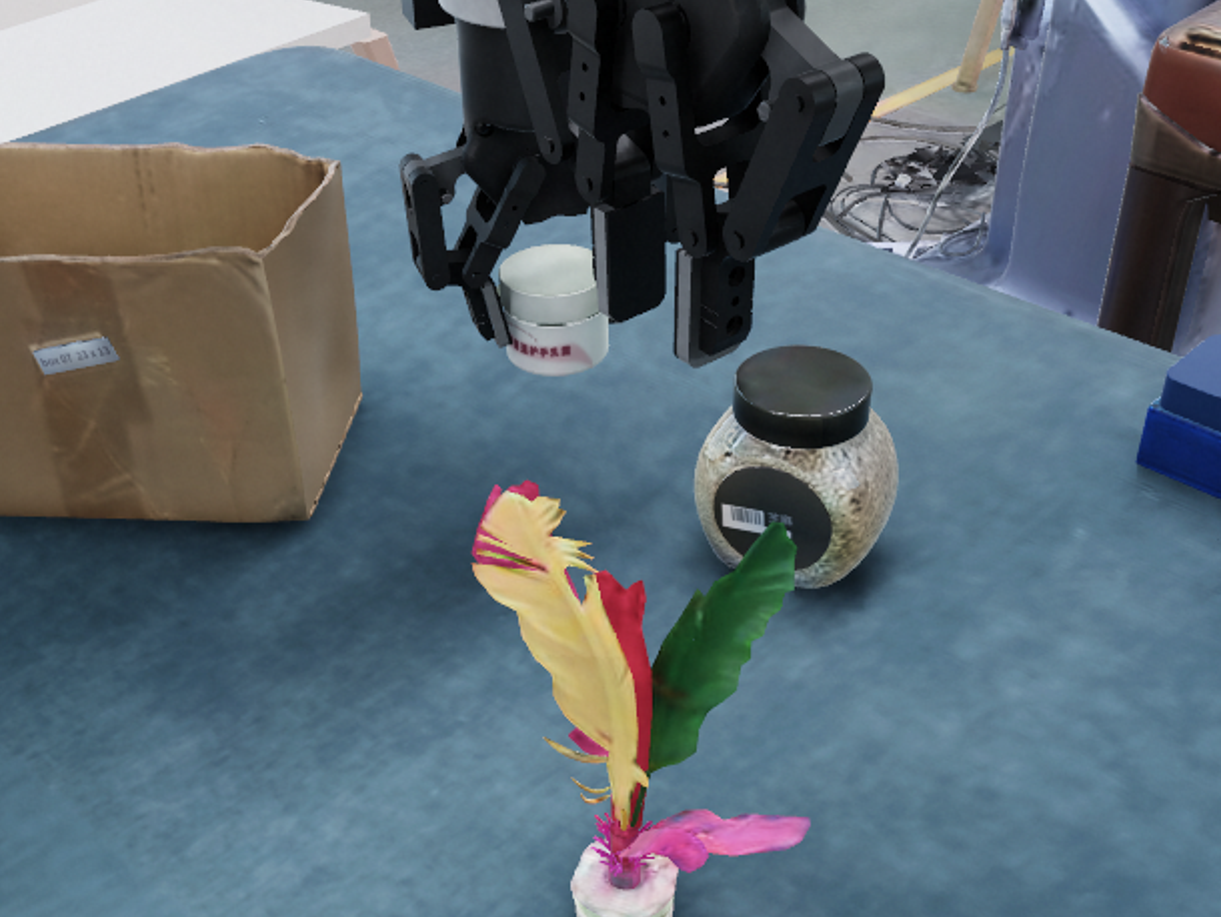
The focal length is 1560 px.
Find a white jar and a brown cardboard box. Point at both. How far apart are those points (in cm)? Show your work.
White jar: at (575, 337), depth ~ 75.6 cm
Brown cardboard box: at (191, 321), depth ~ 75.2 cm
Offset in the image plane ~ 18.5 cm
Depth offset = 75.6 - 75.2 = 0.4 cm
Distance = sqrt(offset in the image plane**2 + depth offset**2) = sqrt(18.5**2 + 0.4**2) = 18.5 cm
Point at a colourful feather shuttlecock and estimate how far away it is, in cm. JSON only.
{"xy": [617, 891], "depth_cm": 59.6}
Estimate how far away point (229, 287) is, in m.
0.739
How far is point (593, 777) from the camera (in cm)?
67.2
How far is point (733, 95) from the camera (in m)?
0.404
